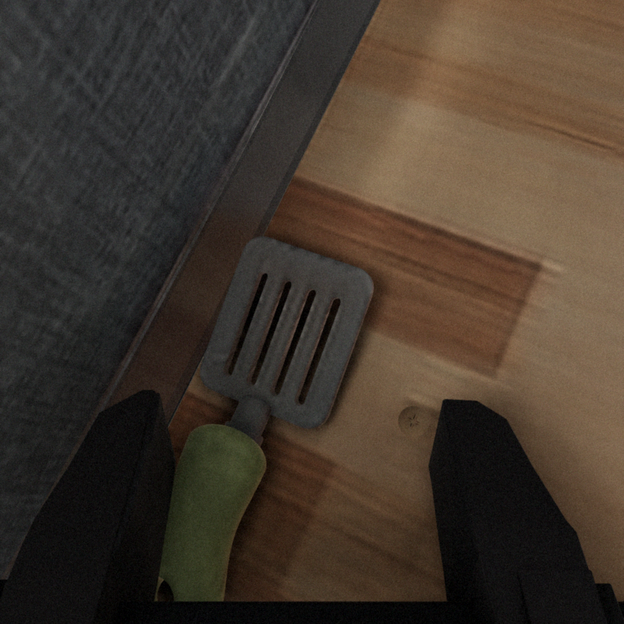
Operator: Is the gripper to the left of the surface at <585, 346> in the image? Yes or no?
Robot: yes
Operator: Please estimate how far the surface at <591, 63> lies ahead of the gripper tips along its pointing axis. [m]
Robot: It's 0.084m.
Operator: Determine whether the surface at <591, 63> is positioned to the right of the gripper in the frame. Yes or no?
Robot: yes
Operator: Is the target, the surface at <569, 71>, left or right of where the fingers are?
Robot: Right, as far as I can tell.
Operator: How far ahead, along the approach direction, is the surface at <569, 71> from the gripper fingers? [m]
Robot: 0.083m in the pointing direction.
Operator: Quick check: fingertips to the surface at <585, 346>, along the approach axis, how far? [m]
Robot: 0.022m forward.
